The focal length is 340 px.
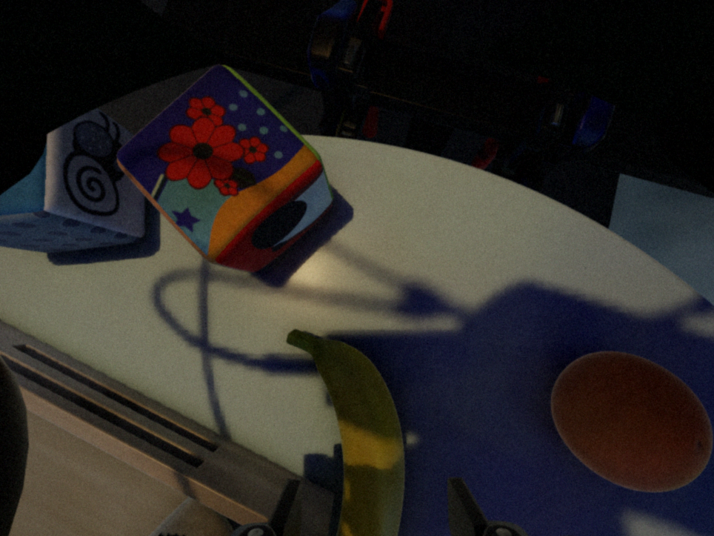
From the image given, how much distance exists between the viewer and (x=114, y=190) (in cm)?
21.4

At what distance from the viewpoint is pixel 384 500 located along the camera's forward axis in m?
0.190

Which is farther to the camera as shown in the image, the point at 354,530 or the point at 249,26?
the point at 249,26

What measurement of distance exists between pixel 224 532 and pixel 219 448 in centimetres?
4.4

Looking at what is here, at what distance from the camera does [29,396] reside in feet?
0.607

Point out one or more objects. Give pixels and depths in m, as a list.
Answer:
- orange (663,429): 0.159 m
- yellow banana (361,440): 0.194 m
- colourful picture cube (225,210): 0.163 m

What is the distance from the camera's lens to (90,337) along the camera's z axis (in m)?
0.241

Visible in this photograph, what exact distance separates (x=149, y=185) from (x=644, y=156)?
0.410 meters

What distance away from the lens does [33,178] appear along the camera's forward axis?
6.57 inches

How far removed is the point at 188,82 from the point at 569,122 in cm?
156.7

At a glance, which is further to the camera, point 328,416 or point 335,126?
point 335,126

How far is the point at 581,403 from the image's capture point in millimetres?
182

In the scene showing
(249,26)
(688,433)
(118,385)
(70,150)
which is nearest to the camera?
(688,433)

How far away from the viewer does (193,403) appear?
0.234 m

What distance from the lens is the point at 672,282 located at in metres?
0.236

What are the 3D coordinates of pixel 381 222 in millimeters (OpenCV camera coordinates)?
(18, -33, 246)

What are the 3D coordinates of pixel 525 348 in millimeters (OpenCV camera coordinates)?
(116, 55, 233)

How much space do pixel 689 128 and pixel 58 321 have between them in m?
0.322
